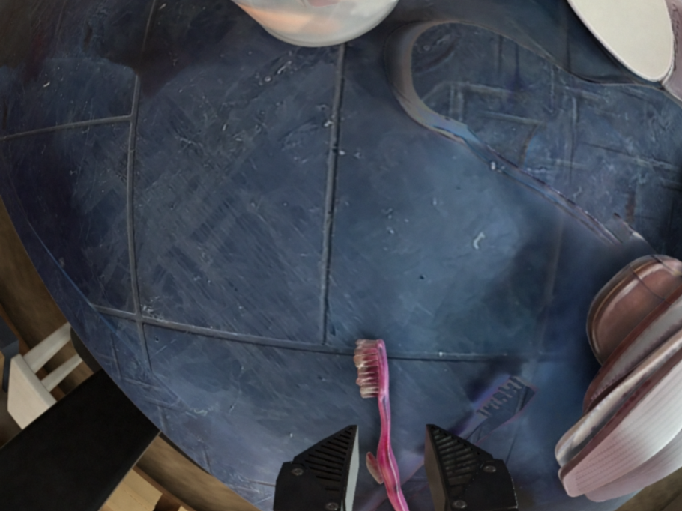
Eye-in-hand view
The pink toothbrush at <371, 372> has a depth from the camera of 17.4 cm.
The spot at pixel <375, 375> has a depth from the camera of 17.5 cm.
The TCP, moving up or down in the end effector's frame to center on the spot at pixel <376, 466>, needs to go 3.1 cm down.
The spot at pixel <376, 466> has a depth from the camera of 18.7 cm.
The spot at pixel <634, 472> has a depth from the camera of 17.1 cm.
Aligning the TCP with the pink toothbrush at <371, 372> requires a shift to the left.
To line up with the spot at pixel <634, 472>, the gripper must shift right.
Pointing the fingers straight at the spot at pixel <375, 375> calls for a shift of 0.9 cm to the left and 4.0 cm up.
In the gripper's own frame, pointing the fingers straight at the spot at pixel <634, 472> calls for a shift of 18.7 cm to the right and 6.5 cm down.
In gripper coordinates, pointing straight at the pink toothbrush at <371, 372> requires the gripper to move up.
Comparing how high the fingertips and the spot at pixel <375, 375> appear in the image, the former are lower.
